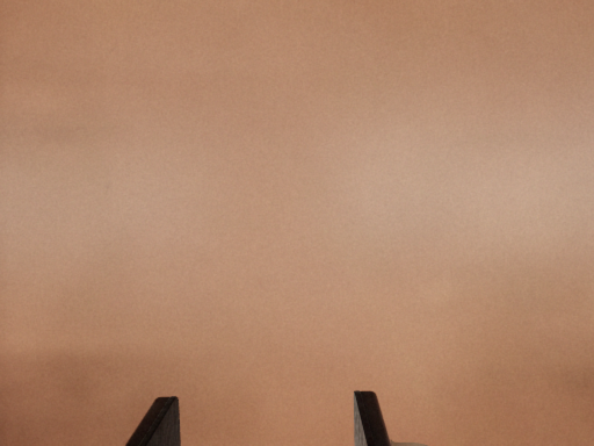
Measured from the camera, pixel 121,149 is 49 centimetres away.
Measured from the camera, pixel 340,167 is 48 centimetres away.
Measured from the camera, pixel 534,292 is 46 centimetres away.
Measured from the camera, pixel 77,382 is 47 centimetres away.
Measured from the camera, pixel 521,429 is 45 centimetres away.
Measured from the camera, pixel 555,235 is 47 centimetres away.
Along the camera's viewing axis, pixel 498,249 is 47 centimetres out.
Going straight from pixel 555,235 to pixel 521,429 covers 19 centimetres.
